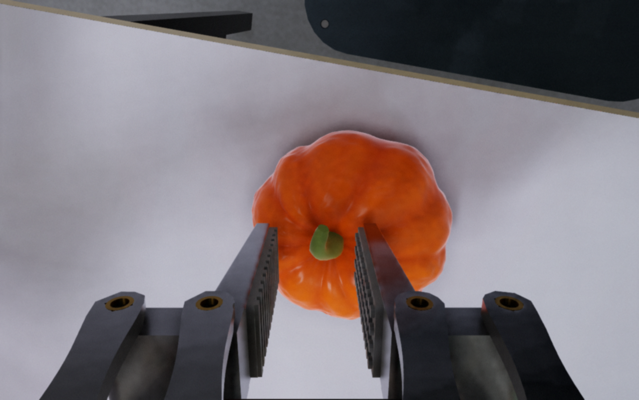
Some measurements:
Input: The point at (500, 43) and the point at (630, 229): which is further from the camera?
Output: the point at (500, 43)
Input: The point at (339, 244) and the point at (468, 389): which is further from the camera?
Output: the point at (339, 244)
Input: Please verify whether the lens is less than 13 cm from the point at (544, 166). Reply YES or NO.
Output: NO
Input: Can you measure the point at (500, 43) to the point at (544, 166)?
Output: 49.3 cm
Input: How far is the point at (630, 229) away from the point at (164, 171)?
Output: 22.3 cm
